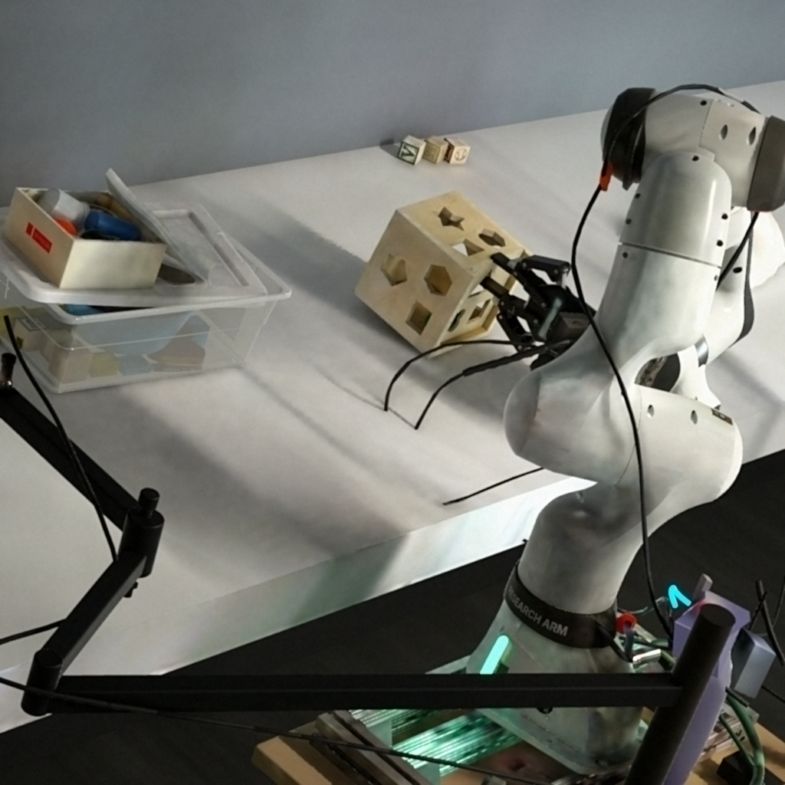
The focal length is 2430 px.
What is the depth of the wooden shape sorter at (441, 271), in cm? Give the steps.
Actual span ≈ 19.6 cm
Edge pixels: (394, 328), (488, 216)
Apparent span = √((488 - 394)² + (328 - 216)²) = 146 px
Depth = focal length · actual span / apparent span = 2430 · 19.6 / 146 = 326.2 cm
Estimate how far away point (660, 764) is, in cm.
224.2
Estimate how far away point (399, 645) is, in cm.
446.4
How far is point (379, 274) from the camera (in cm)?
315.4
